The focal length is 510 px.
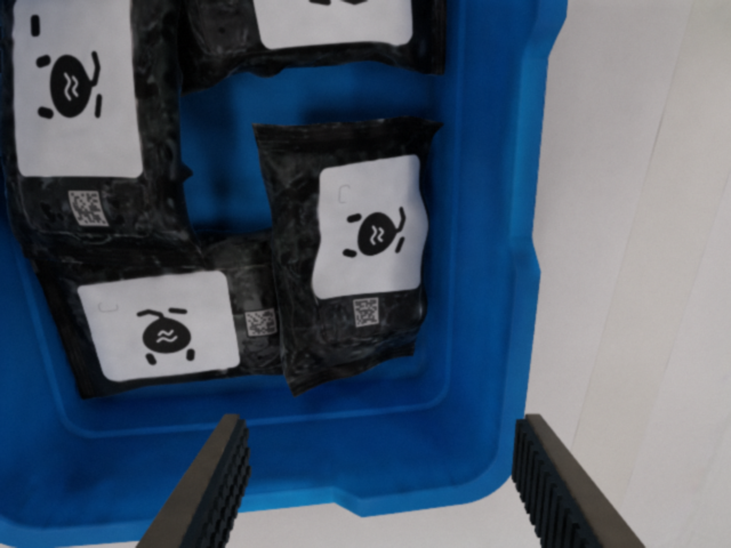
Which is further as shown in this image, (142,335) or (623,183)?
(623,183)

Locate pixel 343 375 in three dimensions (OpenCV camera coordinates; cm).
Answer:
(-1.1, 5.2, 26.0)

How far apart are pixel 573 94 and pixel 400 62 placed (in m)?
0.101

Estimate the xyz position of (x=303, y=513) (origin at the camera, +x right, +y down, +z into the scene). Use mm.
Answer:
(-40, 154, 328)

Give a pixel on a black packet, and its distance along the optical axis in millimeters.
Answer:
[328,313], 240 millimeters

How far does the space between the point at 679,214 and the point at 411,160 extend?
6.56 inches

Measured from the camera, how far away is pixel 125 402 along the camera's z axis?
0.915 feet

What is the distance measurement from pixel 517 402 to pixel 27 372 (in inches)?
8.70

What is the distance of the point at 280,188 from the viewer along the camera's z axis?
0.688 feet

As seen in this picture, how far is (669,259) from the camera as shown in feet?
0.974

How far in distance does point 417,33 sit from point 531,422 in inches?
6.32

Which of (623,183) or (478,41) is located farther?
(623,183)

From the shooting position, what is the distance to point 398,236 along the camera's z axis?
239mm

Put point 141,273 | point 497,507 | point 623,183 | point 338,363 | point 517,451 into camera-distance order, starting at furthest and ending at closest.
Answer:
point 497,507, point 623,183, point 338,363, point 141,273, point 517,451

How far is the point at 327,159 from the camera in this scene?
0.693ft

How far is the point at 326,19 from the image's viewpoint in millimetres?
206

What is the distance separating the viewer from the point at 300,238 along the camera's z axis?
0.222 meters

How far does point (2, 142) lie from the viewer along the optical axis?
0.202 metres
